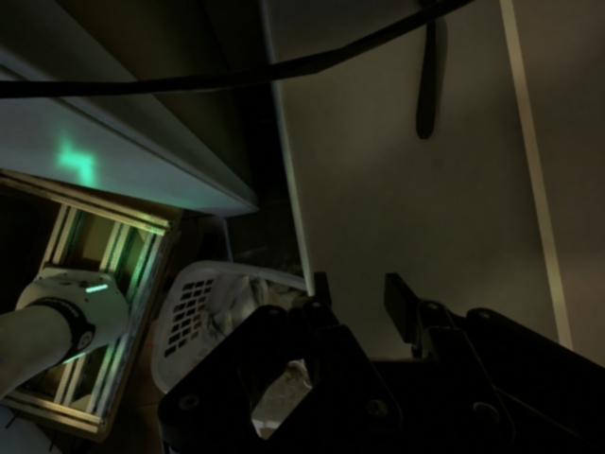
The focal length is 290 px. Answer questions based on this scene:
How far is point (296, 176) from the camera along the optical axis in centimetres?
26.3

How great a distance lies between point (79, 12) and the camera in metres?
0.209

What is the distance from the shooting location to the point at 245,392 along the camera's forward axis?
7.8 cm

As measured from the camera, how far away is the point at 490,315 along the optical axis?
4.59 inches

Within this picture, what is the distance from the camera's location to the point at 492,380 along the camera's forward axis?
11.3 centimetres

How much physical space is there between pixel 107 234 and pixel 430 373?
78.9 centimetres

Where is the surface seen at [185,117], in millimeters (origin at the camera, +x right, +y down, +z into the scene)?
(-167, -156, 410)

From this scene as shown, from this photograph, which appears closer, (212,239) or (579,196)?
(579,196)

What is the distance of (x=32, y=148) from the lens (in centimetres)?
22.7

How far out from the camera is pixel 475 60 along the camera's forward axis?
266 mm

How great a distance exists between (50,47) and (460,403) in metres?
0.249

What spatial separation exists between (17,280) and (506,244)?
0.914 metres

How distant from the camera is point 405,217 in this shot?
0.264 m

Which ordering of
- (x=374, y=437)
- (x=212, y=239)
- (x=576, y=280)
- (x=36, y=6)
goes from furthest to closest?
(x=212, y=239), (x=576, y=280), (x=36, y=6), (x=374, y=437)

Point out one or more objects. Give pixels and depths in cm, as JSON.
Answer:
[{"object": "white laundry basket", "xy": [216, 301], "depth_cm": 105.9}, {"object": "dark utensil", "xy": [426, 90], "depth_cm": 25.8}]

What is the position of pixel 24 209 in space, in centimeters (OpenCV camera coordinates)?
(-59.8, -3.8, 61.5)

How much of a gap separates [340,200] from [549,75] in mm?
216
